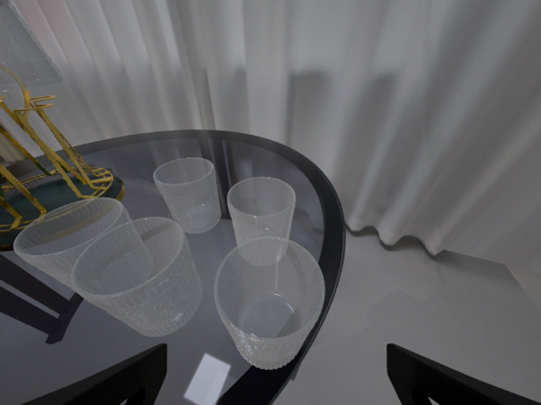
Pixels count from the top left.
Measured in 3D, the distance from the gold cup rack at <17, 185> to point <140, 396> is 352 mm.
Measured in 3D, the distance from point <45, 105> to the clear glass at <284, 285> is 370 mm.
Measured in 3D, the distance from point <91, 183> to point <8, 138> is 135 mm.
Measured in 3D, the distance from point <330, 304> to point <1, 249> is 448 mm.
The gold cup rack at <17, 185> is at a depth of 246 mm.
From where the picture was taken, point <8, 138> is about 300 mm away.
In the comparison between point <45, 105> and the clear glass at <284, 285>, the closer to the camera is the clear glass at <284, 285>.
